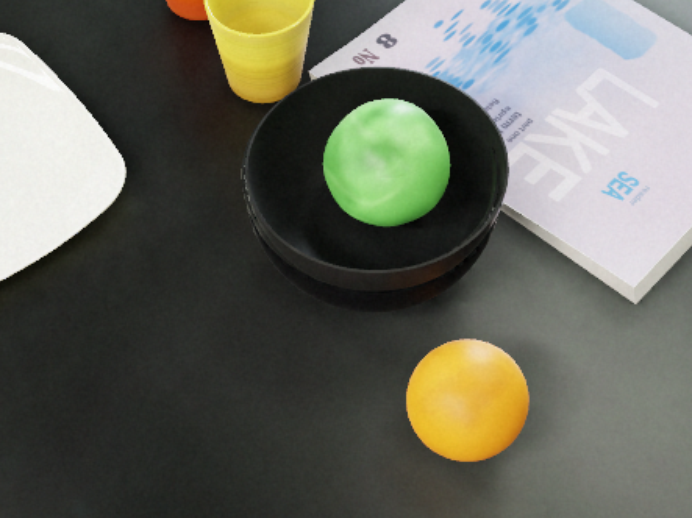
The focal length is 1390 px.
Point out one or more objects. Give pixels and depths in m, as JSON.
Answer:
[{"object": "booklet", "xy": [602, 136], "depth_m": 0.996}, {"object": "green ball", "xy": [383, 147], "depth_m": 0.854}, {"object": "orange ball", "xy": [460, 383], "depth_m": 0.811}]

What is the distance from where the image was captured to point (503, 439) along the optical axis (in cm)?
82.1

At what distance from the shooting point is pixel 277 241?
85.1cm

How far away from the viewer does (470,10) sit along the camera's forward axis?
1.07 metres

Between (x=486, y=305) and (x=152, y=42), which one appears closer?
(x=486, y=305)

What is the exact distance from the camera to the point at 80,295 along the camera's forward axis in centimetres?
93.3

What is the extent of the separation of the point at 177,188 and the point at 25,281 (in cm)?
12.7

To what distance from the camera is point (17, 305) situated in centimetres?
92.9

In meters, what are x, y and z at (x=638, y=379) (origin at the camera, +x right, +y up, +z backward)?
(0.187, -0.078, -0.895)

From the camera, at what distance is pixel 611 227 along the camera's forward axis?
3.114ft

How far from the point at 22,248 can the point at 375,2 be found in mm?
343

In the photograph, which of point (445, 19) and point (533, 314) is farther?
point (445, 19)

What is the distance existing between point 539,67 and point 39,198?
1.236 feet

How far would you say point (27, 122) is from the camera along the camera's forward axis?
1.01 metres

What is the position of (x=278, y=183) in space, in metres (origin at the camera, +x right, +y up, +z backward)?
(-0.045, 0.050, -0.926)

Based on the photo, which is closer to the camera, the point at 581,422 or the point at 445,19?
the point at 581,422

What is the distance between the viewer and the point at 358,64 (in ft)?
3.42

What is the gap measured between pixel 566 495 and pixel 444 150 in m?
0.23
